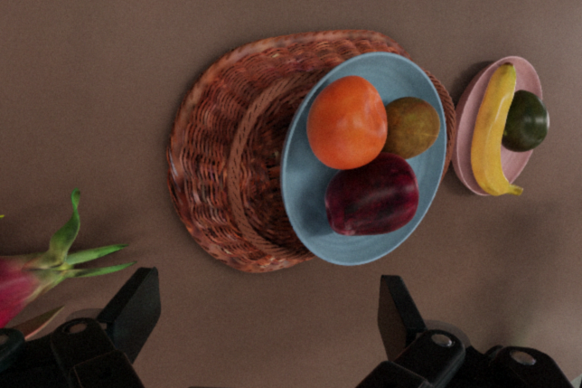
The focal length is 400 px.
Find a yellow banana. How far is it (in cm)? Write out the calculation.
Location: (490, 127)
Opposite edges: (490, 76), (498, 195)
Size in the image = sqrt((498 - 490)^2 + (195 - 76)^2) = 119 px
True size: about 16.8 cm
Distance from the camera = focal length * true size / size in the image = 400 * 16.8 / 119 = 56.5 cm
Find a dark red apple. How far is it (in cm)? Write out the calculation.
Location: (390, 178)
Opposite edges: (327, 216), (416, 180)
Size in the image = sqrt((416 - 327)^2 + (216 - 180)^2) = 96 px
True size: about 8.6 cm
Distance from the camera = focal length * true size / size in the image = 400 * 8.6 / 96 = 35.8 cm
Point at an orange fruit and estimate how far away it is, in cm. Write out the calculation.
Location: (332, 132)
Opposite edges: (332, 82), (360, 166)
Size in the image = sqrt((360 - 332)^2 + (166 - 82)^2) = 89 px
True size: about 7.1 cm
Distance from the camera = focal length * true size / size in the image = 400 * 7.1 / 89 = 31.9 cm
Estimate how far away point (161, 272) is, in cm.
40.6
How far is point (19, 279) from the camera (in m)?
0.283
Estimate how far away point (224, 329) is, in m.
0.464
